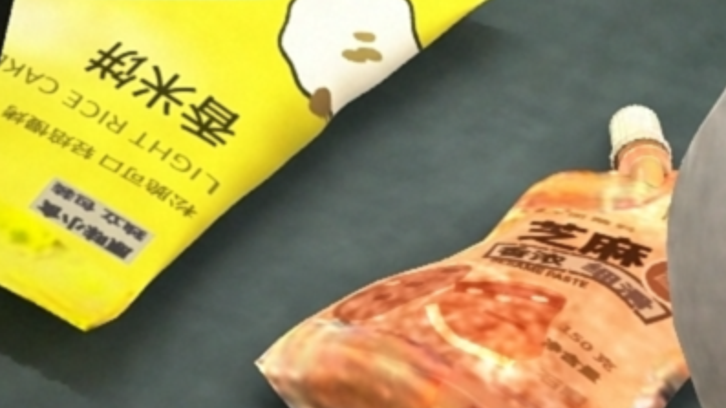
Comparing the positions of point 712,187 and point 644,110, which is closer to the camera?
point 712,187

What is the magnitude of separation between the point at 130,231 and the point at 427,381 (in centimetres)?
11.8

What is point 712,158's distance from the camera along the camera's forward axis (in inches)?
19.57

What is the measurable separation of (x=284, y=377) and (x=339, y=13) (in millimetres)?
167

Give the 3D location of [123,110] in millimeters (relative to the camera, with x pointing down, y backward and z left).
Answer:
(-29, -1084, 75)

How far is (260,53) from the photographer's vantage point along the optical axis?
111.1 centimetres

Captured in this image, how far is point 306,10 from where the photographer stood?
1135 mm

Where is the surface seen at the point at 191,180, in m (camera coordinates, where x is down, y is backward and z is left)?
(-0.007, -1.070, 0.053)

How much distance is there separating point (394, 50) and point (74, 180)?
0.433 ft

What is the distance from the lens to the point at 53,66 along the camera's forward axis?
1096 millimetres

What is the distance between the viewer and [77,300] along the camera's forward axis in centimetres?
103.1

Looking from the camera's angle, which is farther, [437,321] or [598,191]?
[598,191]

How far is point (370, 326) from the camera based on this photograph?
1009mm

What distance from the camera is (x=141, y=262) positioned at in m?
1.046

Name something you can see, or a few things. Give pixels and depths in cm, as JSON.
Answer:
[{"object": "orange pink food pouch", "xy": [591, 335], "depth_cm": 101.2}]

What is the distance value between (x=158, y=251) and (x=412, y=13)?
149mm

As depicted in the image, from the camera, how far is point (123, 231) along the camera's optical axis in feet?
3.455

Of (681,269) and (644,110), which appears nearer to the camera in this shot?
(681,269)
